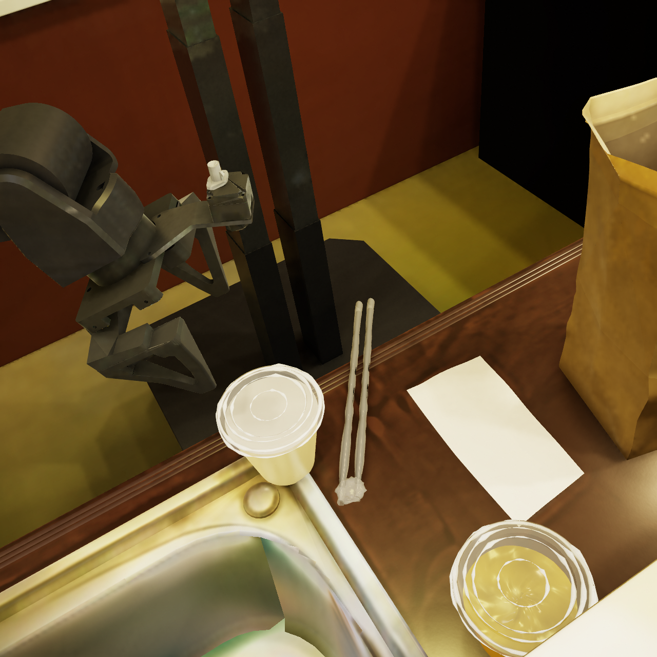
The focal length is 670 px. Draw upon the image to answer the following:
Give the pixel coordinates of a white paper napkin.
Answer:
(533, 481)

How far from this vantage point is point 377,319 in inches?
56.67

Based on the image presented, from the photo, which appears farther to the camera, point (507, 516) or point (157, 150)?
point (157, 150)

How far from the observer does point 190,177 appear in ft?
5.86

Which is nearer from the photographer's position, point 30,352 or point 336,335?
point 336,335

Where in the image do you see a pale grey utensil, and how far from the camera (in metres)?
(353, 494), 0.563 metres

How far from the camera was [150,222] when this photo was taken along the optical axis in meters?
0.45

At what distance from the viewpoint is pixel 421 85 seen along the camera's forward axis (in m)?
2.00

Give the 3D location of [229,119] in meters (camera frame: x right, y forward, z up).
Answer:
(-0.139, 0.933, 0.293)

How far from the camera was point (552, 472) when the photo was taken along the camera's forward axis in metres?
0.56

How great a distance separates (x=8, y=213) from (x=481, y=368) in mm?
435

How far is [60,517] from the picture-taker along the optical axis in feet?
1.95

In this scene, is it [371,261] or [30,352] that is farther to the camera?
[30,352]

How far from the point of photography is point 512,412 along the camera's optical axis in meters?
0.60

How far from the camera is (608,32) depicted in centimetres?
155.3

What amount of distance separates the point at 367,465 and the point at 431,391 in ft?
0.32

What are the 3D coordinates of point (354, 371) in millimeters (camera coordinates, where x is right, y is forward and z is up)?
(26, 656, -43)

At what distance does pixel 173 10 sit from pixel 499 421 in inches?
24.97

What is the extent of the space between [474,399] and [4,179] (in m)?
0.43
